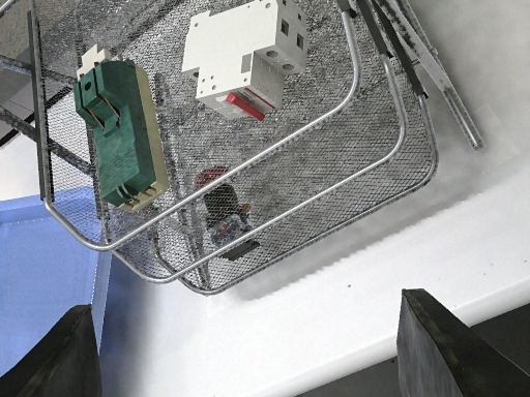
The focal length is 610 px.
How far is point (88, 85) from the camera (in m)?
0.455
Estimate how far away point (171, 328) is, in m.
0.610
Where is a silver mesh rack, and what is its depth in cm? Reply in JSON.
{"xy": [391, 17], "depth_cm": 43.6}
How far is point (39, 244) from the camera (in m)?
0.703
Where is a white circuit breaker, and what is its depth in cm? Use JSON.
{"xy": [266, 35], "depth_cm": 37.5}
